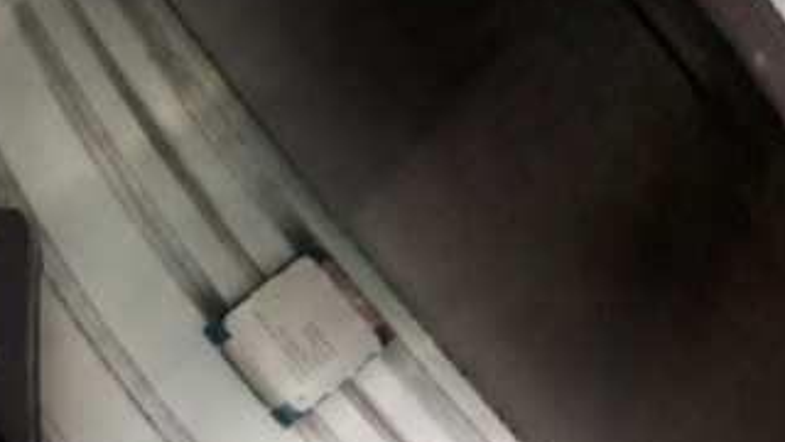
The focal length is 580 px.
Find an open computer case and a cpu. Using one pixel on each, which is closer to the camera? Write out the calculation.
Open computer case: pixel (396, 3), depth ~ 8.5 cm
Cpu: pixel (295, 315), depth ~ 19.1 cm
Comparison: 8.5 < 19.1
Closer to the camera: open computer case
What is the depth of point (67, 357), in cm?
17.3
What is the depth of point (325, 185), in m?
0.19
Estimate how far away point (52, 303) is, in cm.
17.7
